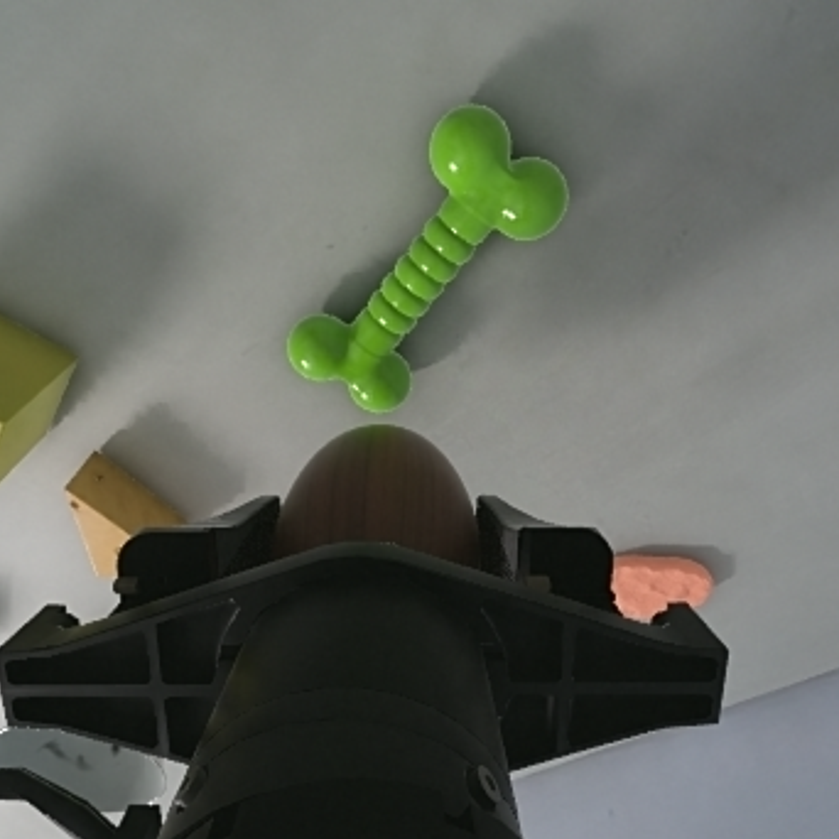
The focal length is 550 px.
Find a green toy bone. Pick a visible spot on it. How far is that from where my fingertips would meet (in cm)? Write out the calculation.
Where the fingertips would meet: at (378, 525), depth: about 21.3 cm
Green toy bone: at (477, 131), depth: about 19.2 cm
Forward = object depth - fingertip depth = 19.2 - 21.3 = -2.1 cm
Right of the fingertips: about 3.5 cm
Down from the fingertips: about -14.2 cm
Total distance = sqrt(forward^2 + right^2 + down^2) = sqrt((-2.1)^2 + 3.5^2 + (-14.2)^2) = 14.8 cm
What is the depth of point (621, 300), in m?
0.255
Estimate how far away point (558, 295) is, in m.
0.254
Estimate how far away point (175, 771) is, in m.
0.502
